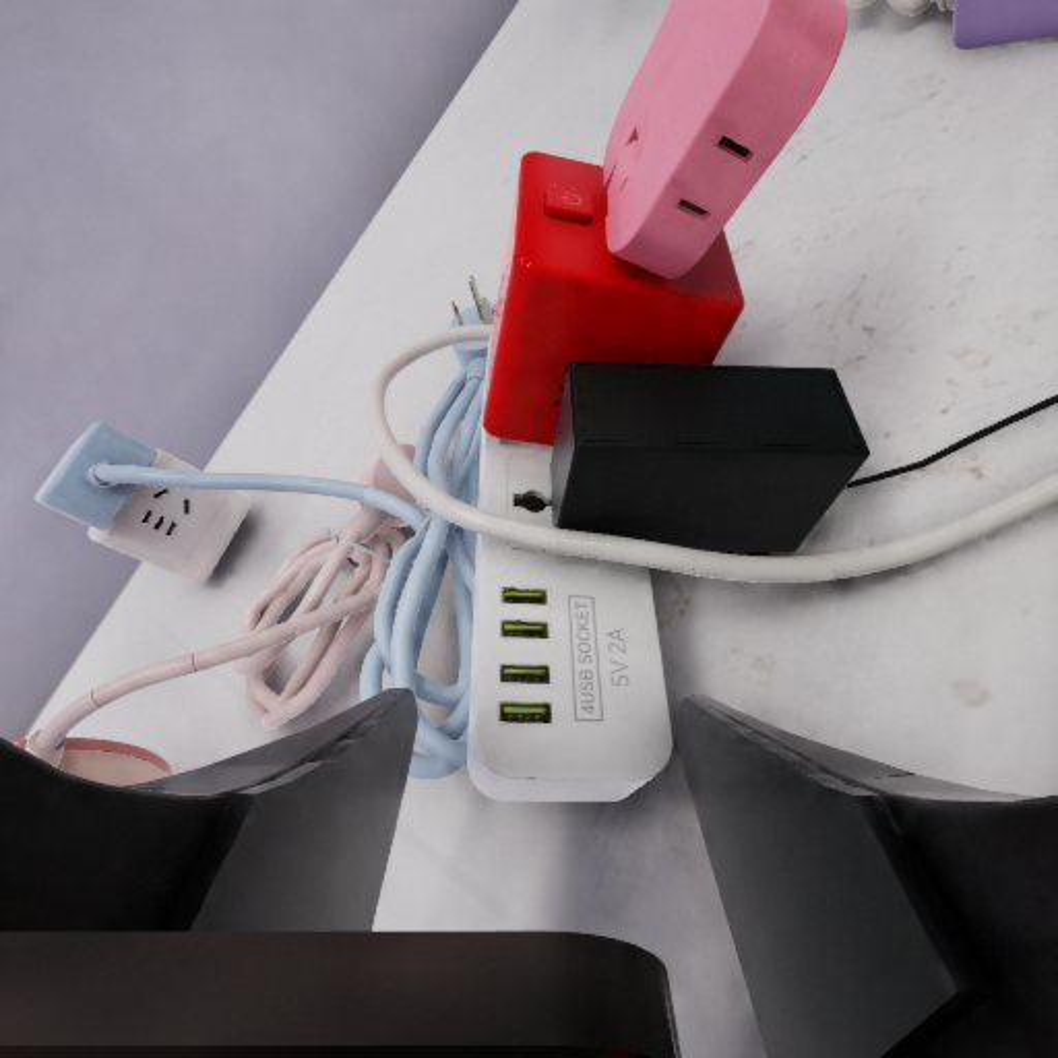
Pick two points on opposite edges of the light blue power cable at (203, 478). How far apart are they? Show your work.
Actual span ≈ 10.8 cm
Endpoints: (95, 471), (363, 490)
Apparent span = √((363 − 95)² + (490 − 471)²) = 269 px
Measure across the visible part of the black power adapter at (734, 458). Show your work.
Actual span ≈ 7.7 cm
Endpoints: (552, 453), (865, 462)
Apparent span = √((865 − 552)² + (462 − 453)²) = 313 px
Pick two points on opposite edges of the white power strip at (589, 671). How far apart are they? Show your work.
Actual span ≈ 5.0 cm
Endpoints: (471, 666), (663, 675)
Apparent span = √((663 − 471)² + (675 − 666)²) = 192 px
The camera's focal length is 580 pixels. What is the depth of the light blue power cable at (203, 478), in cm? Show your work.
Depth = focal length × actual span / apparent span = 580 × 10.8 / 269 = 23.3 cm
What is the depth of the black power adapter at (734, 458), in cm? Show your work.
Depth = focal length × actual span / apparent span = 580 × 7.7 / 313 = 14.3 cm
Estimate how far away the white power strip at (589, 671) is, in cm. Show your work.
Depth = focal length × actual span / apparent span = 580 × 5.0 / 192 = 15.1 cm
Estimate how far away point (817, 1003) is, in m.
0.08
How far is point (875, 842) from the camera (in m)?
0.06
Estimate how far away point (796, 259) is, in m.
0.23
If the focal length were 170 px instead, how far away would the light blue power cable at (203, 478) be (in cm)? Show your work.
Depth = focal length × actual span / apparent span = 170 × 10.8 / 269 = 6.8 cm
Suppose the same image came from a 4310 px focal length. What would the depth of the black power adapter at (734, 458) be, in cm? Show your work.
Depth = focal length × actual span / apparent span = 4310 × 7.7 / 313 = 106.0 cm
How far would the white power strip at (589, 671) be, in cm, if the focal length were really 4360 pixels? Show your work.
Depth = focal length × actual span / apparent span = 4360 × 5.0 / 192 = 113.5 cm
